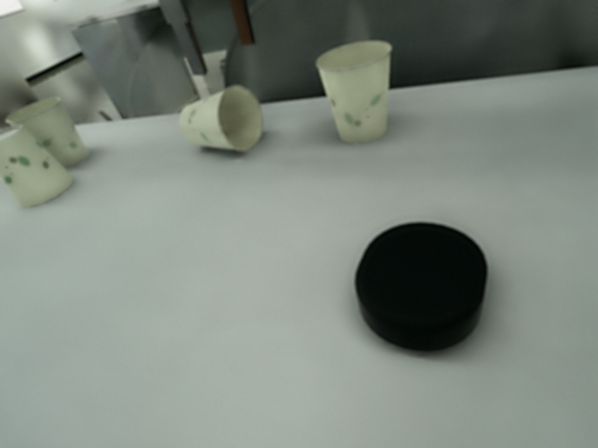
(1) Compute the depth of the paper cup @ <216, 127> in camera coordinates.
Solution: Roughly 40.0 cm from the viewpoint.
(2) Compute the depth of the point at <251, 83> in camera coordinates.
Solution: Roughly 54.3 cm from the viewpoint.
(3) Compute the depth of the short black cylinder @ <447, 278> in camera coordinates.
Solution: Roughly 19.9 cm from the viewpoint.
